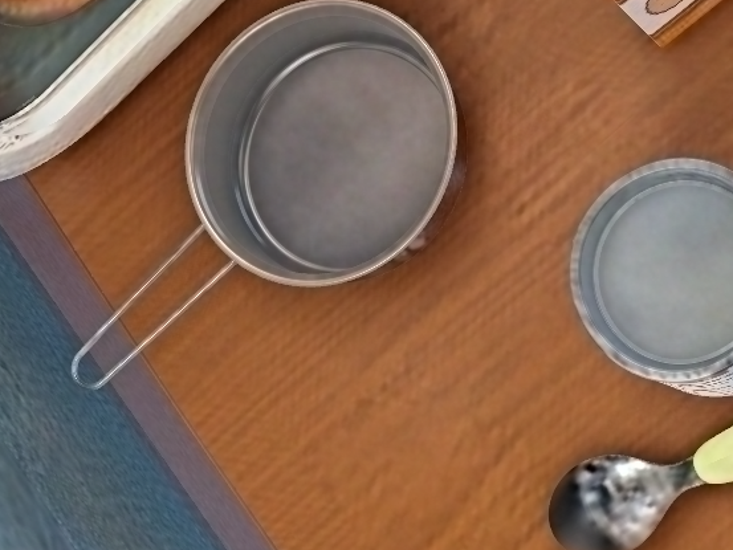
distance from camera to the saucepan @ x=353, y=114?
(1) 28.9 inches (2) 13.2 inches
(1)
How far is the spoon @ x=613, y=492 from where the picture was taken?
(1) 26.2 inches (2) 45.8 inches
(1)
What depth would a depth sensor at the camera report for the spot at x=420, y=481?
(1) 27.8 inches (2) 12.9 inches
(1)
The spot at x=9, y=318 closer than the spot at x=325, y=220?
(1) Yes (2) No
(2)
Could you figure out which of the spot at x=89, y=424 and the spot at x=546, y=271 is farther away?
(1) the spot at x=89, y=424 (2) the spot at x=546, y=271
(1)
how far away is the spot at x=727, y=74 from the camera in this shot
(1) 9.8 inches (2) 16.3 inches (3) 27.0 inches
(3)
